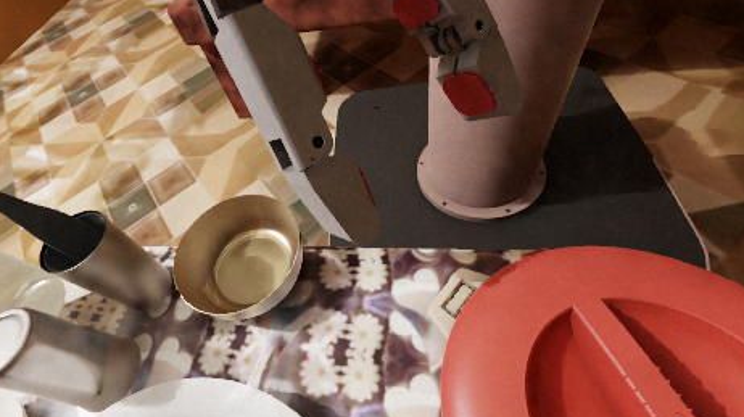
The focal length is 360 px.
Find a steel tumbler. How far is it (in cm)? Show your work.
Location: (111, 266)
Edge pixels: (94, 292), (122, 231)
Size in pixels = √((122 - 94)² + (292 - 231)²) = 67 px
Physical size ≈ 5.6 cm
Distance = focal length × physical size / size in pixels = 360 × 5.6 / 67 = 30.1 cm
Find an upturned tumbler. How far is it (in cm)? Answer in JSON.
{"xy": [18, 337], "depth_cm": 24.9}
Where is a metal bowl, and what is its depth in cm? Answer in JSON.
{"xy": [214, 266], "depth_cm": 37.7}
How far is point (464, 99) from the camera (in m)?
0.229
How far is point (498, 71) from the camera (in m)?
0.212
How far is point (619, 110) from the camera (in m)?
0.598
